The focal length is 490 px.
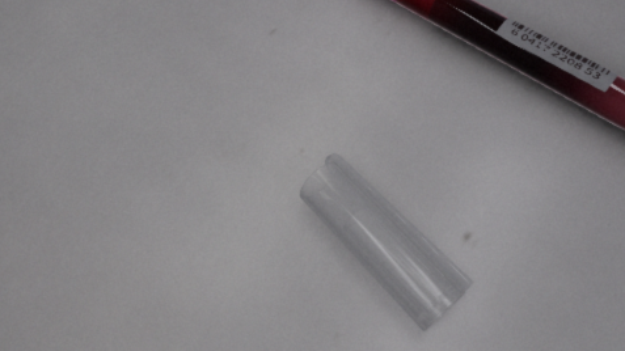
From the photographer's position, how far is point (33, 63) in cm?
14.3

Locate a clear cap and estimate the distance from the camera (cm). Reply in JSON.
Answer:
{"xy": [349, 199], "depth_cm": 10.5}

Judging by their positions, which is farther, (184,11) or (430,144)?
(184,11)

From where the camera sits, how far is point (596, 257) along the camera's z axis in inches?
4.31

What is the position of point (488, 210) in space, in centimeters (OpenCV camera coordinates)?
(4.1, 0.8, 11.6)

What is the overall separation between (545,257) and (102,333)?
0.324 ft

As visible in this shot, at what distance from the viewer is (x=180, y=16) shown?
0.490 feet

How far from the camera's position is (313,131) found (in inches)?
5.04

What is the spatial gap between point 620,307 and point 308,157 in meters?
0.076

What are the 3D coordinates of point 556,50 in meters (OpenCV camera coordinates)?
(0.061, -0.031, 0.123)

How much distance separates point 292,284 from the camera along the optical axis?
10.9cm

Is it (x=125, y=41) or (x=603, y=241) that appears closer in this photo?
(x=603, y=241)

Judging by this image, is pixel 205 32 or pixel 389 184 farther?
pixel 205 32

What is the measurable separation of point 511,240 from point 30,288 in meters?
0.110

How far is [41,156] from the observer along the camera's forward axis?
0.128 meters

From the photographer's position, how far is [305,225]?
0.380 feet

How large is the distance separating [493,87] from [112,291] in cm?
10.8

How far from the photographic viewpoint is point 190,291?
11.0 centimetres
